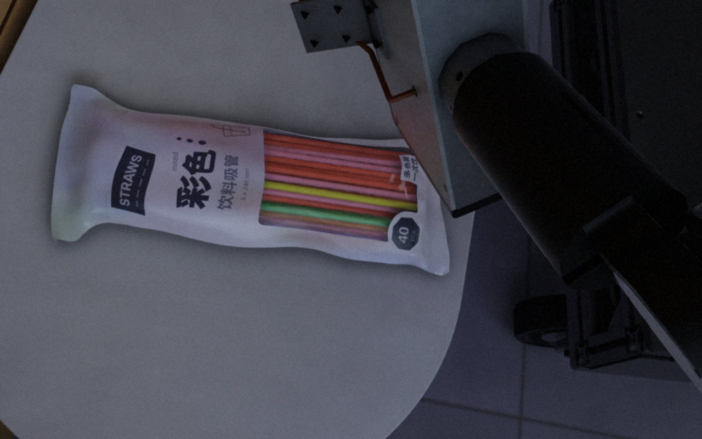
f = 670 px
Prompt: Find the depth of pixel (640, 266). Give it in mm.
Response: I'd estimate 170 millimetres.

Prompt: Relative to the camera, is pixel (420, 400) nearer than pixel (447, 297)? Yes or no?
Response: No

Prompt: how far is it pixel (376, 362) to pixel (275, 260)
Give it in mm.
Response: The distance is about 110 millimetres.

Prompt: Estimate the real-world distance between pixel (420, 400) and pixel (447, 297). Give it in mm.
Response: Looks like 436 millimetres.

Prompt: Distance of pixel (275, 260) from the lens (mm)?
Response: Somewhere near 520 millimetres.

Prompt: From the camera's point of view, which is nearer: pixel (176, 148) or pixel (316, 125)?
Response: I'd say pixel (176, 148).

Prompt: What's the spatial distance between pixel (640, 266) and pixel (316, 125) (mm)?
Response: Estimated: 422 millimetres.

